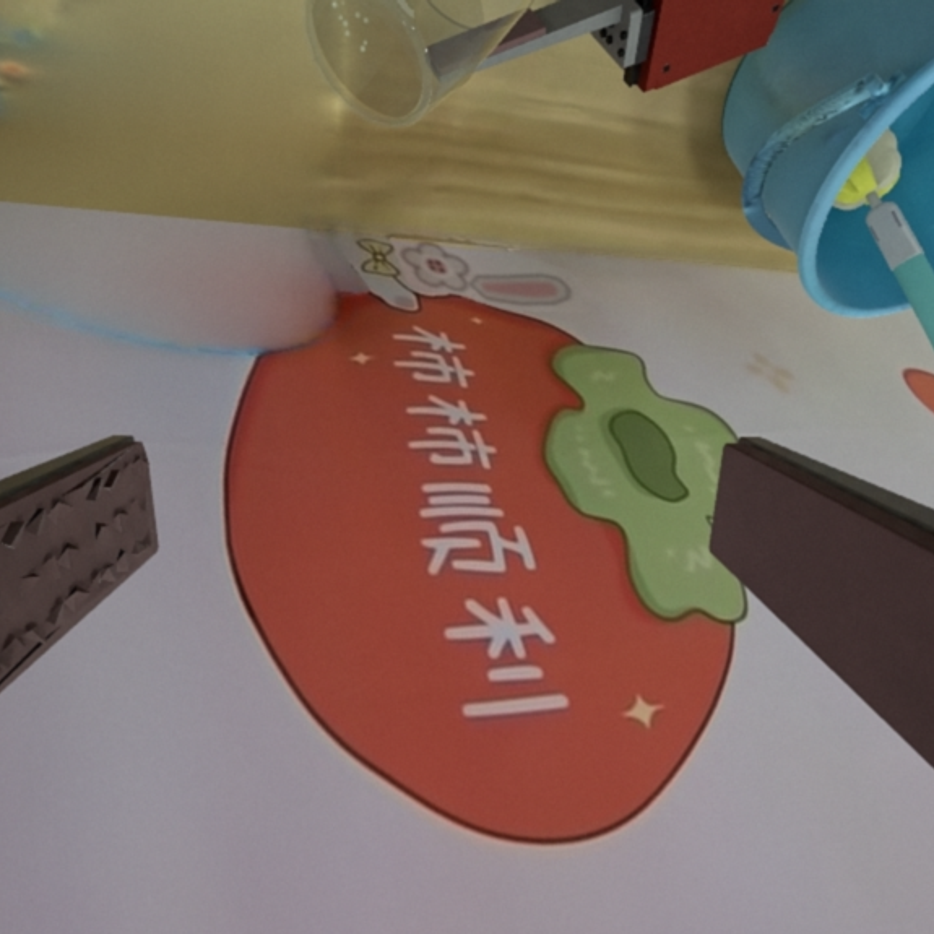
* **offset from gripper axis to point 566,36 (centimetres; count left and down as positive):** -6.0, -15.1
* **point 821,88 in-plane end effector correction (centimetres; count left and down as positive):** -24.4, -15.9
* **distance, fingertips to point 639,25 (centimetres):** 29.8
